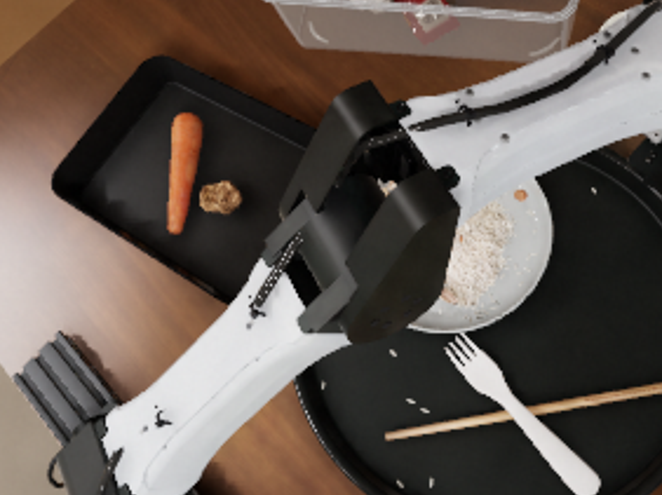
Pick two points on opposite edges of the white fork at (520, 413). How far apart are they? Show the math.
True span ≈ 15.6 cm
Endpoints: (452, 342), (595, 492)
Apparent span = √((595 - 452)² + (492 - 342)²) = 207 px
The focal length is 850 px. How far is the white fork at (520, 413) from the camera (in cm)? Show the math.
Distance = focal length · true span / apparent span = 850 · 15.6 / 207 = 64.1 cm
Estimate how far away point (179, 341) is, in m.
0.789
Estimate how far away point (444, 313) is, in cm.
73.7
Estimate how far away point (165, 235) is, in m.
0.840
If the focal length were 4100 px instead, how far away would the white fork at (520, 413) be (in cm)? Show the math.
Distance = focal length · true span / apparent span = 4100 · 15.6 / 207 = 309.0 cm
